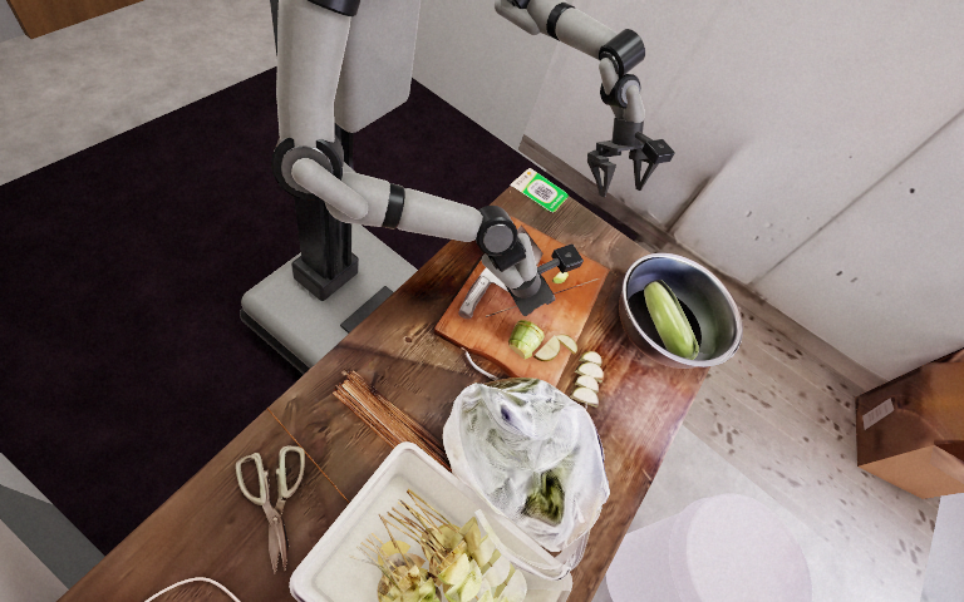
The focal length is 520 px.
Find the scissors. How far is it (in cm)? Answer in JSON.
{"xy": [279, 539], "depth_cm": 77.0}
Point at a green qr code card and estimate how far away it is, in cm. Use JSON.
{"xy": [531, 178], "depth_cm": 128.2}
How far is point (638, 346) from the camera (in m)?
1.060
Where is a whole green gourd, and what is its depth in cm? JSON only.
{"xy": [675, 341], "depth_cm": 106.2}
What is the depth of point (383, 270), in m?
1.693
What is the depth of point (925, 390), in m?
1.804
